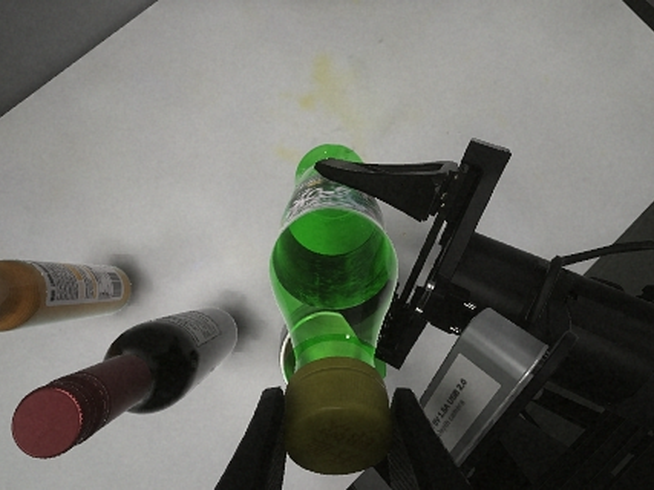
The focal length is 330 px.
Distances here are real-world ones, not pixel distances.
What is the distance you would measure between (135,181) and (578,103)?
0.559 metres

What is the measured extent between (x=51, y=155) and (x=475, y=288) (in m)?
0.466

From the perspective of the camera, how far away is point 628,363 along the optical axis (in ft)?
0.469

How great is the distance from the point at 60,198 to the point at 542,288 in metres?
0.466

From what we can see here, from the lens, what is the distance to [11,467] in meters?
0.345

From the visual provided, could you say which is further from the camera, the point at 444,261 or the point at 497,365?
the point at 444,261

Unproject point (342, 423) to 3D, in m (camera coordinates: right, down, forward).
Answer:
(0.004, 0.045, 0.085)

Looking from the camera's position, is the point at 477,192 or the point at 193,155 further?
the point at 193,155

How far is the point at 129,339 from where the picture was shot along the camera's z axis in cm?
21.1

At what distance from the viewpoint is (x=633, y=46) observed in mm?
443

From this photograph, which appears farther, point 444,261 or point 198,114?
point 198,114

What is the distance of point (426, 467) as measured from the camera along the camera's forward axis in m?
0.070

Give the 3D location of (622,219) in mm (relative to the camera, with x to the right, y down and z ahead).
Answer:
(368, -31, 416)

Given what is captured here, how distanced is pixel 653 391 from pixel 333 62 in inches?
16.55

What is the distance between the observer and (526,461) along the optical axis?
66.8 centimetres

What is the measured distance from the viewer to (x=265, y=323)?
1.235 ft

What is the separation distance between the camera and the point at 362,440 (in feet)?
0.289
